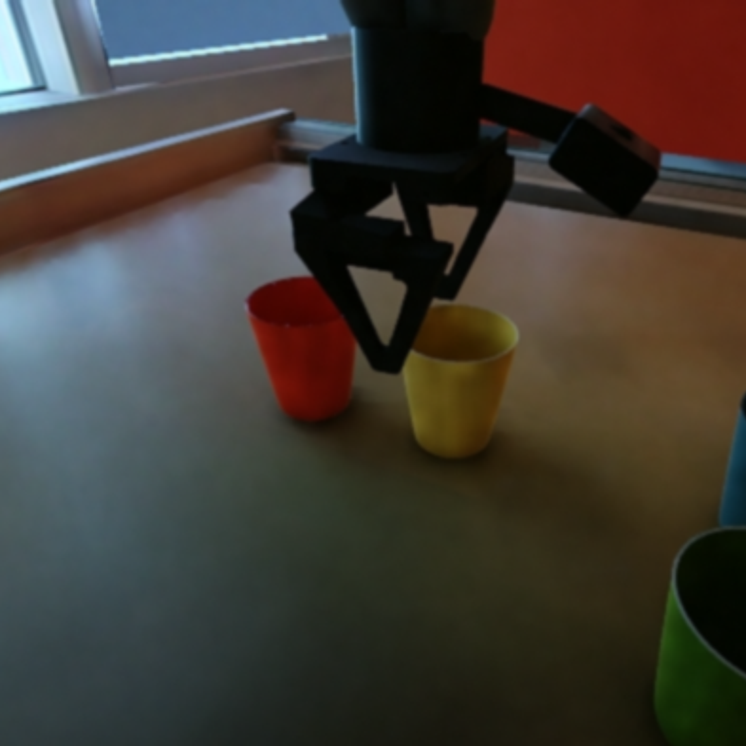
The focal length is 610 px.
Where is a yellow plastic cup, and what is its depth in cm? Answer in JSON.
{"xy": [467, 373], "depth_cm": 36.4}
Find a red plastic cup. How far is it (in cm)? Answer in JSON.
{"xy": [317, 350], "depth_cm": 40.4}
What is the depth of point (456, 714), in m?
0.276
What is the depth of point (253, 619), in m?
0.313
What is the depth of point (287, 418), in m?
0.451
